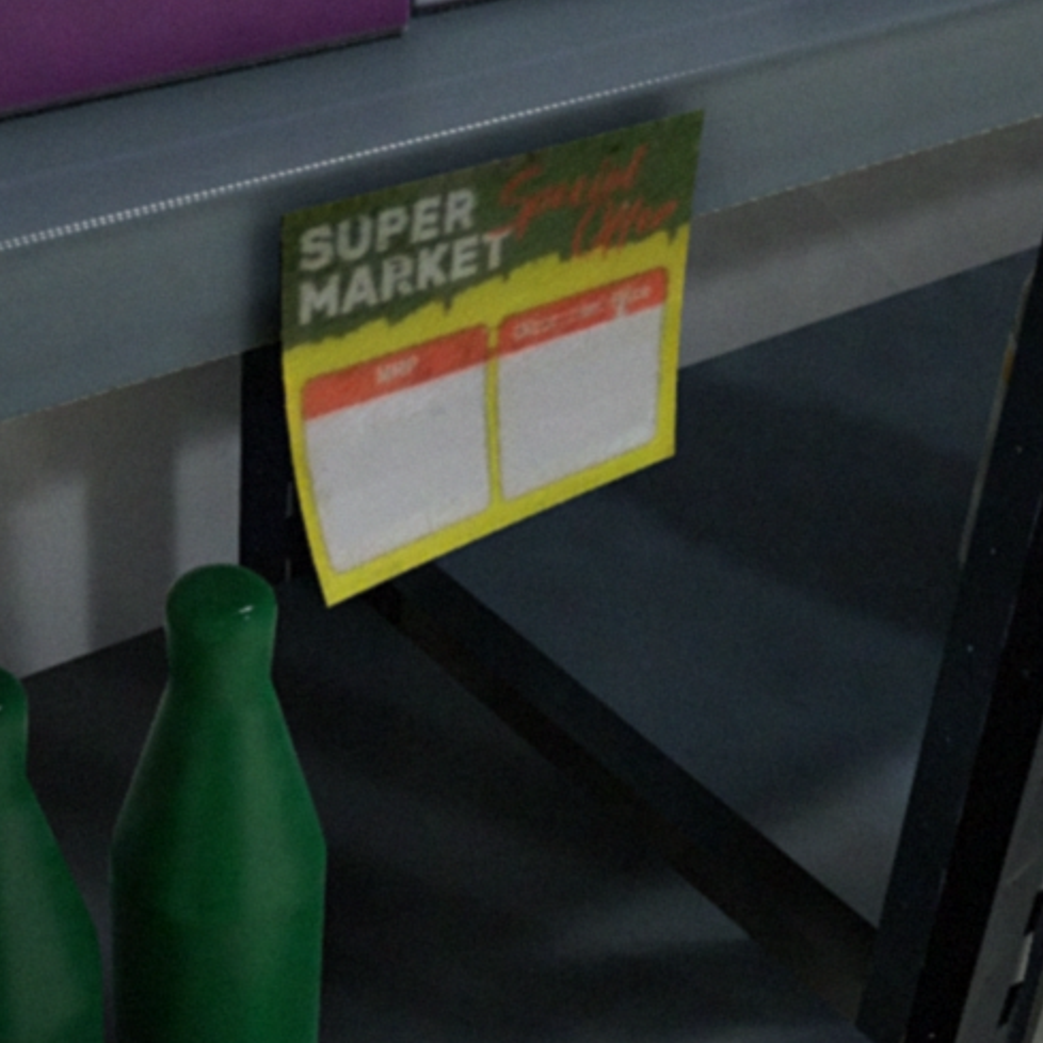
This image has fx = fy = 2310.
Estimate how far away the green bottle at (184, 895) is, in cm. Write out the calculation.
True size ≈ 5.9 cm
Opposite edges: (108, 895), (324, 895)
Size in the image = 324 - 108 = 216 px
Depth = focal length × true size / size in the image = 2310 × 5.9 / 216 = 63.1 cm
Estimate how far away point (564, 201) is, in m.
0.39
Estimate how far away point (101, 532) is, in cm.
98.9
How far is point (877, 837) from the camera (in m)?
0.87
